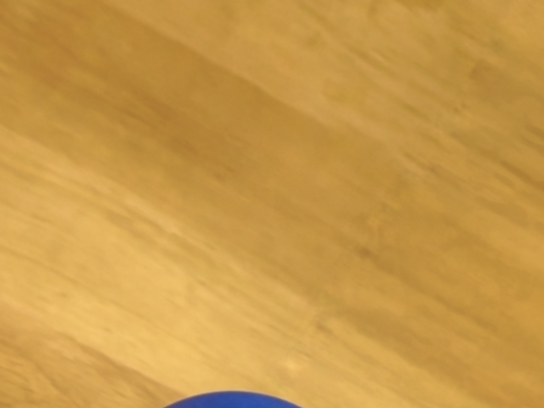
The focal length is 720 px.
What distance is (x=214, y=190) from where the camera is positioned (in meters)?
0.170

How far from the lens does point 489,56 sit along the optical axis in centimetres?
16.5

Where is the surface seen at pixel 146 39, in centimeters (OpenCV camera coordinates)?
(-2.8, -3.7, 16.2)

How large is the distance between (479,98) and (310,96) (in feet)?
0.127

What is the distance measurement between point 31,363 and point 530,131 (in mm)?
133

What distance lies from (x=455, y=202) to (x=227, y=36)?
0.215ft

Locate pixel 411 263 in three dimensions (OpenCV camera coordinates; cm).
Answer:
(3.4, 1.4, 17.5)

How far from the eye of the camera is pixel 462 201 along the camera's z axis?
0.564 feet

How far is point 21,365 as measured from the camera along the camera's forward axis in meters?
0.180

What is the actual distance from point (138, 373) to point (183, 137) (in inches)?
2.41

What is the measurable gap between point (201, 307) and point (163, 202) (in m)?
0.028

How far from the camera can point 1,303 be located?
0.576 ft

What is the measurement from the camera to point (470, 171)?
0.170 m

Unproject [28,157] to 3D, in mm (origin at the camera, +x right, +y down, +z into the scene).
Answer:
(-57, -11, 168)

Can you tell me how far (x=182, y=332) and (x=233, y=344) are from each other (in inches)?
0.52

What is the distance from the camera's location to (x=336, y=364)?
0.181 m

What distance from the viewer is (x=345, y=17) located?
6.38 inches

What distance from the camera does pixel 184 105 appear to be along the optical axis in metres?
0.166
